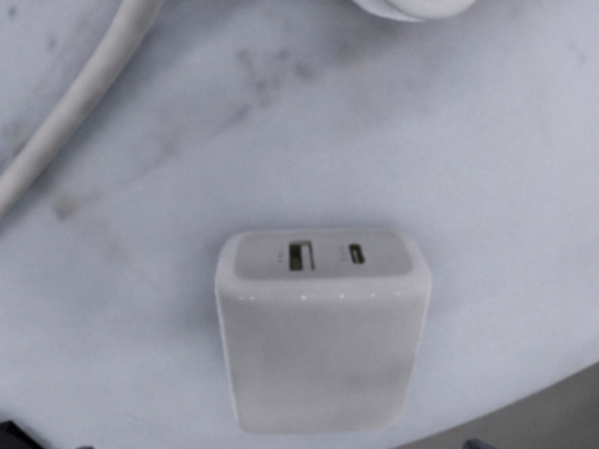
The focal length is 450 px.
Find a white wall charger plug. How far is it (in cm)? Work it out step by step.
Location: (311, 353)
Endpoints: (221, 333), (423, 328)
Span in the image = sqrt((423 - 221)^2 + (333 - 328)^2) = 202 px
Physical span ≈ 4.4 cm
Distance from the camera = focal length * physical span / span in the image = 450 * 4.4 / 202 = 9.8 cm
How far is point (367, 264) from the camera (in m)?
0.095
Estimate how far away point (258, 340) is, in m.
0.093
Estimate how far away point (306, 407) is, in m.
0.104
